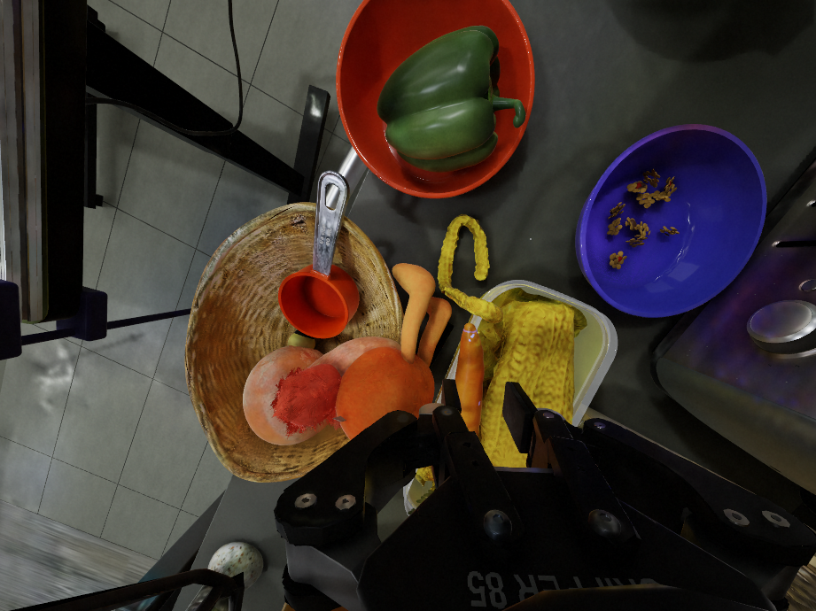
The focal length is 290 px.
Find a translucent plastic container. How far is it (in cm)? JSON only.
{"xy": [594, 363], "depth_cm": 24.0}
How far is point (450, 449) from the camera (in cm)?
8.9
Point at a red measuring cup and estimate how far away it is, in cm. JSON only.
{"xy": [314, 302], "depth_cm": 27.1}
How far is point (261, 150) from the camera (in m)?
0.712
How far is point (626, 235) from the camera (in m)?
0.269
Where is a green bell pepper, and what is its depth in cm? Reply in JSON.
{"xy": [452, 119], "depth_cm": 18.3}
